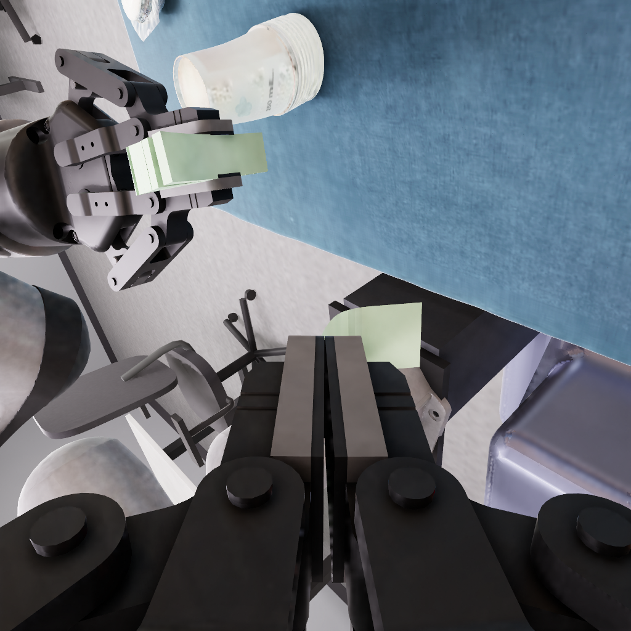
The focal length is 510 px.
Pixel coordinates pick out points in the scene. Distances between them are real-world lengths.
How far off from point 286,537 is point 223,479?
11mm

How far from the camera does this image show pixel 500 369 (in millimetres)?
689

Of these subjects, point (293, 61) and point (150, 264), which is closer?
point (150, 264)

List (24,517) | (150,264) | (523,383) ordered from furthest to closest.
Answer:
(523,383) → (150,264) → (24,517)

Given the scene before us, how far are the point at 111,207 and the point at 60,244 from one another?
73 mm

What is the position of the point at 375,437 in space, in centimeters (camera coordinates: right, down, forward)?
(0.8, 1.6, 6.7)

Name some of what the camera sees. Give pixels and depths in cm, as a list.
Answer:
- pale green block [184,154]: 21.1 cm
- cup [231,67]: 40.3 cm

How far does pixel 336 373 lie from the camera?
0.267 ft

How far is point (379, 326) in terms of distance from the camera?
13.0 centimetres

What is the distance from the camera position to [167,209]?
259 mm

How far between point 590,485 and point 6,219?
1.606 ft

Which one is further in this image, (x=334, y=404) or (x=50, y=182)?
(x=50, y=182)

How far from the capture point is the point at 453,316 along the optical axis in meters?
0.574

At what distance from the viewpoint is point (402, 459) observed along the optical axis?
0.200ft

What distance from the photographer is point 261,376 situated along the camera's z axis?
8.8 cm

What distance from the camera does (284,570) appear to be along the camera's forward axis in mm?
47

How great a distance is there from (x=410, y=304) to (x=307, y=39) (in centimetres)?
38.9

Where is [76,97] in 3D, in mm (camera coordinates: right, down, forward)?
(-130, -118, 278)
